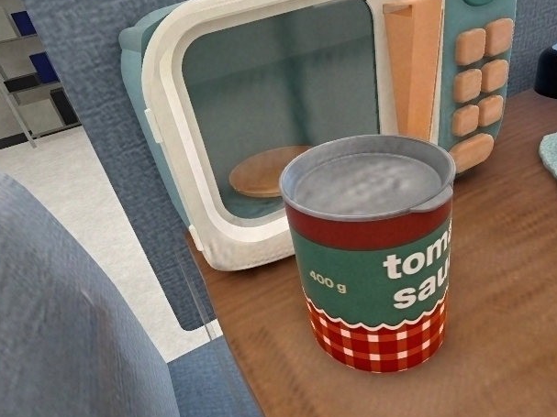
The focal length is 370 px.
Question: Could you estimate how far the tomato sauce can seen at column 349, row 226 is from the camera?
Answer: ~118 mm

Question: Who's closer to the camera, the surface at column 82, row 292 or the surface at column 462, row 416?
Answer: the surface at column 462, row 416

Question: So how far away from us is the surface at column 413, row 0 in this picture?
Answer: ~173 mm

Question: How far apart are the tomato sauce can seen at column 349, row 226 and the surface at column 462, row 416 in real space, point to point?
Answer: ~87 mm

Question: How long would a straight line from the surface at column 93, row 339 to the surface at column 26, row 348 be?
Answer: ~89 mm

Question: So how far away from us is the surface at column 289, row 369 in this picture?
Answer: ~166 mm

